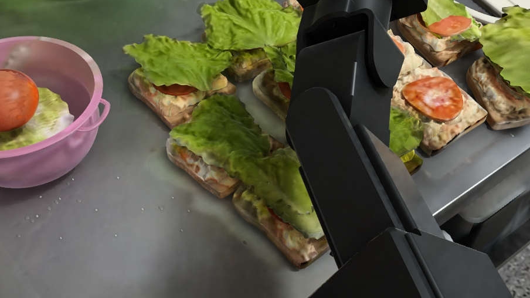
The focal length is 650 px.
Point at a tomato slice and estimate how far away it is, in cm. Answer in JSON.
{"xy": [420, 94], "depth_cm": 70.3}
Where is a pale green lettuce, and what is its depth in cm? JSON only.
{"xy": [442, 9], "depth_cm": 79.3}
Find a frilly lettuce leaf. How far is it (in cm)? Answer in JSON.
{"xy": [513, 35], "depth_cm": 71.6}
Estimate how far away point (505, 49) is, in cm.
71.8
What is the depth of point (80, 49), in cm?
63.9
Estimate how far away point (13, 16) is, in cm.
79.1
